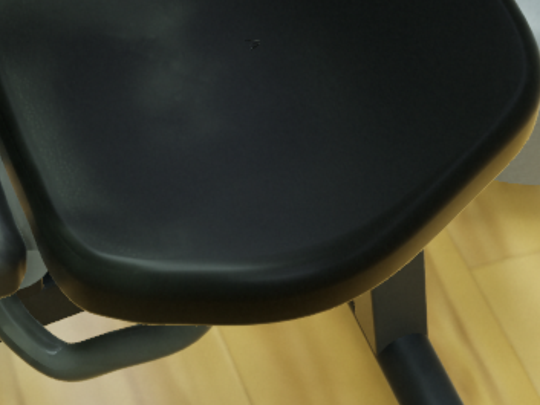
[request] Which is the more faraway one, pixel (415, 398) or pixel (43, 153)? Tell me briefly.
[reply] Pixel (415, 398), by depth.
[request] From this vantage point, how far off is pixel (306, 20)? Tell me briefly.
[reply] Roughly 1.28 m from the viewpoint.
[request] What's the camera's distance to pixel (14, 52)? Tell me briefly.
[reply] The camera is 1.27 m from pixel (14, 52).
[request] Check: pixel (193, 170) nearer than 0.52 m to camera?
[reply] No
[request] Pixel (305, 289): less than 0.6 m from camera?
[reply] No
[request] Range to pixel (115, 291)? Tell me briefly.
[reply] Looks like 1.17 m.
